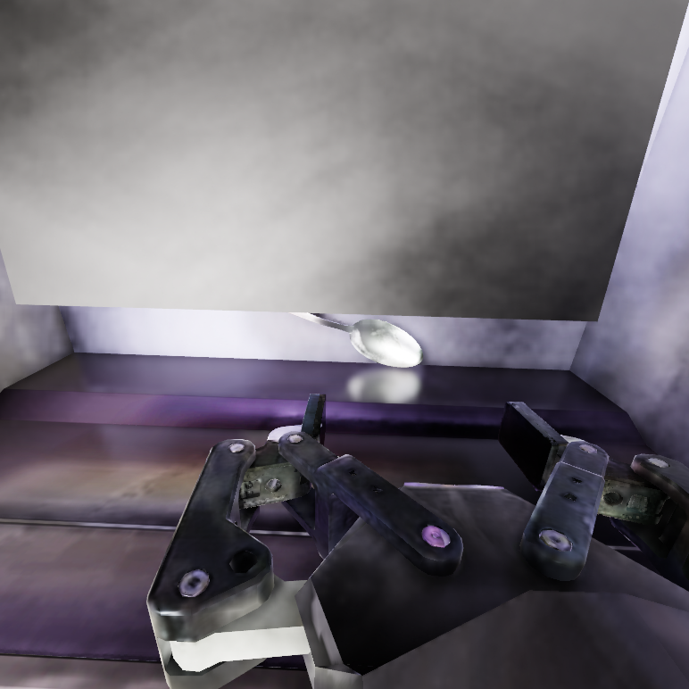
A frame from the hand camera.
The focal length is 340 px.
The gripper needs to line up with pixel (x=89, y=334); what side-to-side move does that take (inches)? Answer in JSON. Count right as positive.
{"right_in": -9.8}

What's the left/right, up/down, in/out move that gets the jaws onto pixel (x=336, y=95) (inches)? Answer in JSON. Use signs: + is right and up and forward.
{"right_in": -1.5, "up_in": 5.2, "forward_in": 0.7}

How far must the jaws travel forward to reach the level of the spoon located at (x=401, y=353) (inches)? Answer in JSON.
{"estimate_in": 4.4}

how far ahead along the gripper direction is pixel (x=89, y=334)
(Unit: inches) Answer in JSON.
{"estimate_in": 4.6}

